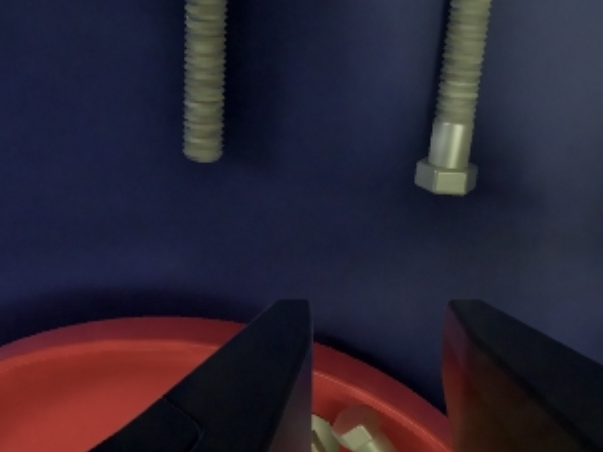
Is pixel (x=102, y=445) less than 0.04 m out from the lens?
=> No
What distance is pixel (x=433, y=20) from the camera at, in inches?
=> 5
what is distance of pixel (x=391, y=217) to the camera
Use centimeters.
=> 14
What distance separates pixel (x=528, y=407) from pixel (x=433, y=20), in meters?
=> 0.06
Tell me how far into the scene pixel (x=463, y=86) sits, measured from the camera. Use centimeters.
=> 12
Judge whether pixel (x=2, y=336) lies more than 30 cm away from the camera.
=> No
